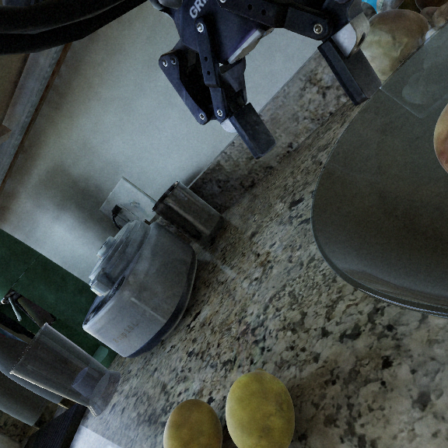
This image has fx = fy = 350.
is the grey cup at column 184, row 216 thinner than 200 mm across Yep
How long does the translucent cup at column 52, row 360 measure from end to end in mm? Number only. 186
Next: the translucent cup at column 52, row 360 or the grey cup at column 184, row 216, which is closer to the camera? translucent cup
